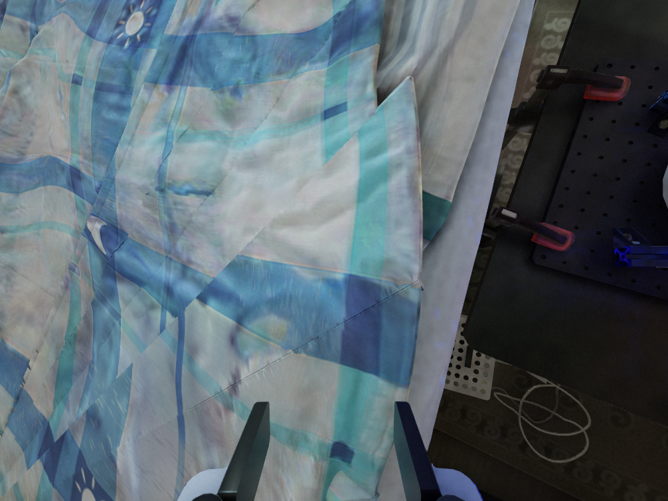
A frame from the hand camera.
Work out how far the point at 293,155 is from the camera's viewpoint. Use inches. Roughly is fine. 8 inches
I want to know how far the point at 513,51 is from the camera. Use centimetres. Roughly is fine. 21 centimetres
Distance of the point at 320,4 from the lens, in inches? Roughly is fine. 8 inches
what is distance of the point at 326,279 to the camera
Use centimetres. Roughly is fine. 17 centimetres
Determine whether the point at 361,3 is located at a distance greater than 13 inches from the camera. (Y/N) N
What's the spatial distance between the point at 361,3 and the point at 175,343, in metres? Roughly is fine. 0.33 metres
